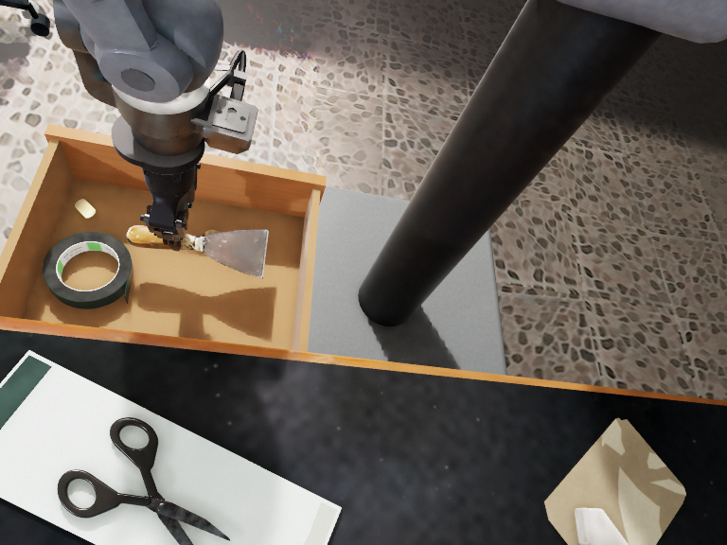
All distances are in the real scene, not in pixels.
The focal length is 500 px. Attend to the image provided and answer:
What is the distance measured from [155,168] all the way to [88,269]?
26.4cm

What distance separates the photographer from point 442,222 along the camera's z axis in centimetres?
74.0

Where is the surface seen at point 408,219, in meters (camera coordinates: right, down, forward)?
(0.073, -0.086, 0.808)

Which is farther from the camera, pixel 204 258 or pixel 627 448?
pixel 204 258

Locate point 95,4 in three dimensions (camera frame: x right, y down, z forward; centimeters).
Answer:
(-15.4, -15.4, 28.8)

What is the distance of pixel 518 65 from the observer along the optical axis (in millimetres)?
526

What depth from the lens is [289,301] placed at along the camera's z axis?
68.3 cm

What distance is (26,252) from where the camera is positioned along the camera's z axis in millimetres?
573

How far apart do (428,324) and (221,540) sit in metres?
0.758

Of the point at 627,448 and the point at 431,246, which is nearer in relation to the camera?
the point at 627,448

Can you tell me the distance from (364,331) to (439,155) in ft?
1.526

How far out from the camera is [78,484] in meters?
0.387

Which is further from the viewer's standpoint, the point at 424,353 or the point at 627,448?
the point at 424,353

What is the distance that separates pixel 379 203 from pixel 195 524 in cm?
92.2

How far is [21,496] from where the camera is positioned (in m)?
0.374

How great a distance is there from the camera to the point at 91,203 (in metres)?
0.673

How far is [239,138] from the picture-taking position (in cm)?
42.2
